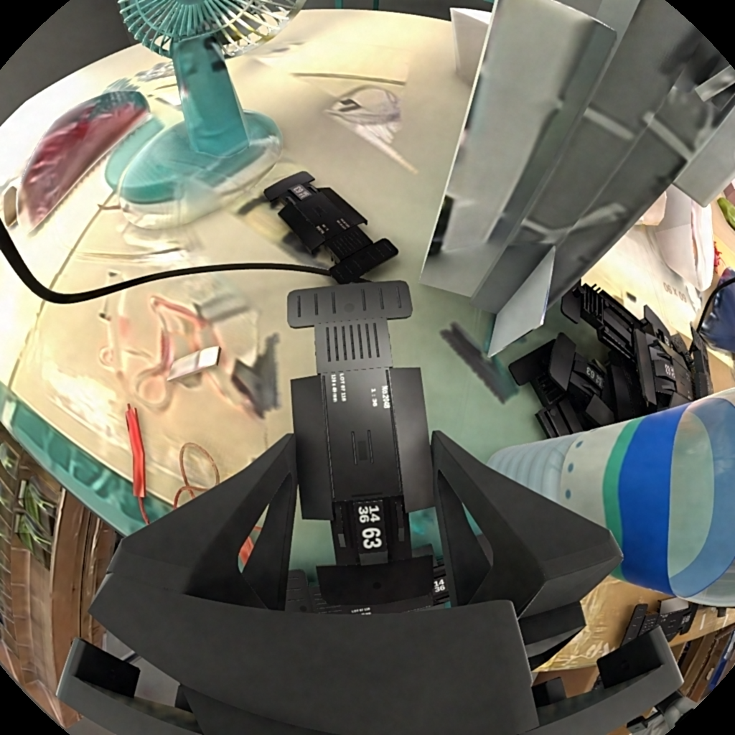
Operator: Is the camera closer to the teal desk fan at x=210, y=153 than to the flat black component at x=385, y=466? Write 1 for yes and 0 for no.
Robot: 0
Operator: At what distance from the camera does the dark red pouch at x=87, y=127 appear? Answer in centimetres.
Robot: It's about 23.1 centimetres away.
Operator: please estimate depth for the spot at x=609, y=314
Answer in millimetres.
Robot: The camera is 202 millimetres from the spot at x=609, y=314.
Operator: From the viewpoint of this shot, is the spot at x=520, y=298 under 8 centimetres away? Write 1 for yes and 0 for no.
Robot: 0
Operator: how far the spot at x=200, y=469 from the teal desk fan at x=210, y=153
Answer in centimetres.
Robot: About 26.0 centimetres.
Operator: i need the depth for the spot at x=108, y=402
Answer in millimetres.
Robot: Maybe 189 millimetres.
